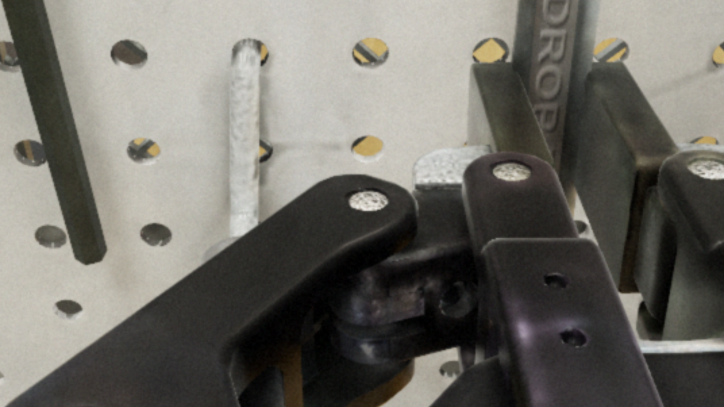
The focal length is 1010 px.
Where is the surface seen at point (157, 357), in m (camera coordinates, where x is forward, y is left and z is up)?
(0.095, 0.019, -0.015)

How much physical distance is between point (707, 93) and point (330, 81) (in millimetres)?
82

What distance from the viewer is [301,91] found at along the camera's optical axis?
0.714ft

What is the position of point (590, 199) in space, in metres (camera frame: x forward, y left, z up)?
(0.161, -0.037, 0.001)

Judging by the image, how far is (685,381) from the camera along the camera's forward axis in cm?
9.6

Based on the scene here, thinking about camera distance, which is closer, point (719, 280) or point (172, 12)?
point (719, 280)

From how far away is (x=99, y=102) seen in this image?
0.713 feet

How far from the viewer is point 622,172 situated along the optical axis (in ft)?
0.469

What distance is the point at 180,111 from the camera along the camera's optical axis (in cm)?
22.0

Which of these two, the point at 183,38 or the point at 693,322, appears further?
the point at 183,38

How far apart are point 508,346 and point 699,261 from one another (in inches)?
1.38

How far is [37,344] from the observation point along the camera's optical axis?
265mm

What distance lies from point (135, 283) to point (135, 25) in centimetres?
7.5

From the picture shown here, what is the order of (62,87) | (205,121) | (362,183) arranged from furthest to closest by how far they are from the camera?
1. (205,121)
2. (62,87)
3. (362,183)

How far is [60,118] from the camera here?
0.194 metres

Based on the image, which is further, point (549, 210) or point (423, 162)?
point (423, 162)

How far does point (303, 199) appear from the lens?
12.1 centimetres

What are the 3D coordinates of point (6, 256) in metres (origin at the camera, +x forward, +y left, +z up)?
(0.245, 0.087, -0.013)

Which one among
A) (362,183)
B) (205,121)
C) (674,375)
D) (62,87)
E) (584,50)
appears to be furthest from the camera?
(205,121)

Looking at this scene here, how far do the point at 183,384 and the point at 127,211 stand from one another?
0.152m

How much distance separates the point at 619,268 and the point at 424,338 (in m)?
0.034

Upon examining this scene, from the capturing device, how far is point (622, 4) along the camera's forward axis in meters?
0.206

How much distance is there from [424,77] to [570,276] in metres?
0.123
